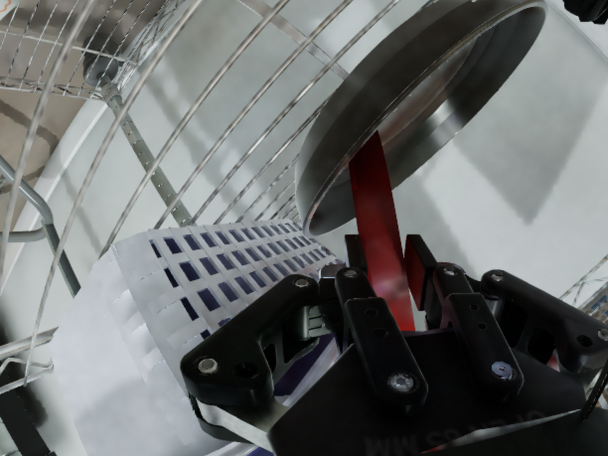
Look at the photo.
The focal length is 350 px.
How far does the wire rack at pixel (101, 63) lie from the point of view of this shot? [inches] 22.2 in.
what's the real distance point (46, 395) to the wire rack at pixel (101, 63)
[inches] 42.1 in.
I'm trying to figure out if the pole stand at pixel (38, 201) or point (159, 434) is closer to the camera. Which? Point (159, 434).
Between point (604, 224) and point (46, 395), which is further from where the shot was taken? Point (46, 395).
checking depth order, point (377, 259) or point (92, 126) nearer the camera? Point (377, 259).
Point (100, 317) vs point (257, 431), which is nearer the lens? Point (257, 431).
